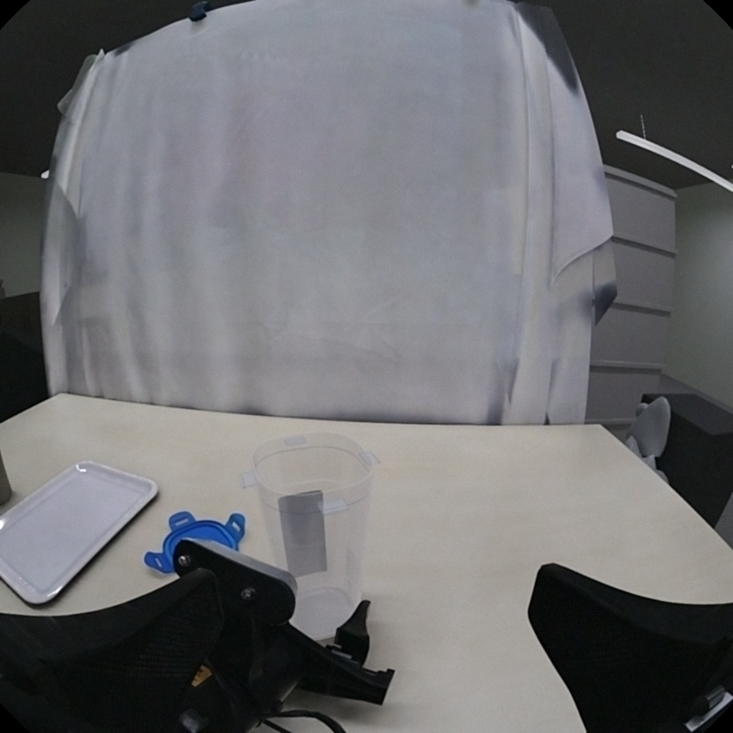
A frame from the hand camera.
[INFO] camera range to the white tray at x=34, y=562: 20.9cm.
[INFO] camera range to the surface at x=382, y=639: 22.4cm.
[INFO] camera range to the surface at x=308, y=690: 15.3cm.
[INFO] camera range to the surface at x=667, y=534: 28.7cm.
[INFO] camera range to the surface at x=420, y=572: 30.0cm.
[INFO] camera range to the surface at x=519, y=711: 14.1cm.
